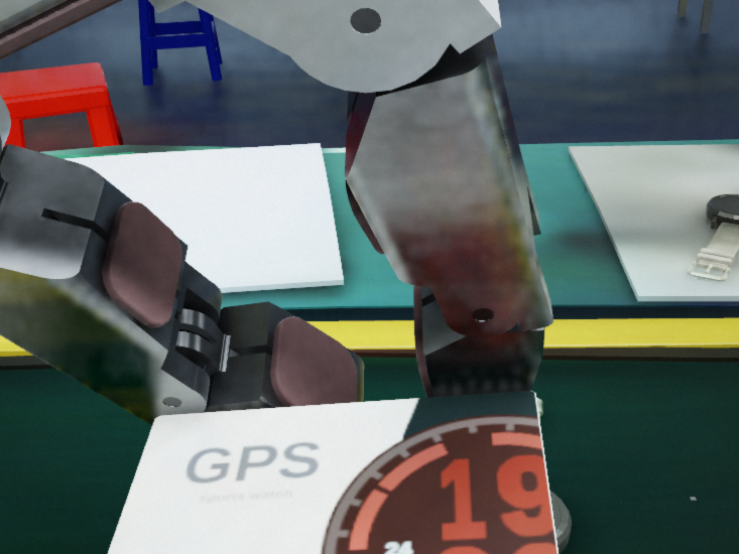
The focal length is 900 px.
1. Distance of the spot at pixel x=525, y=274 from the lens? In metres, please.
0.190
2. What distance separates the spot at pixel x=14, y=42 from the camera? In metres, please.
0.143
3. Need to know how much deeper the spot at pixel x=237, y=385 is than the spot at pixel x=399, y=102. In metres, please.
0.083
4. depth of the spot at pixel x=130, y=548
In metres, please.
0.202
5. Nearer to camera: the spot at pixel x=309, y=22, or the spot at pixel x=203, y=263?
spot at pixel x=309, y=22
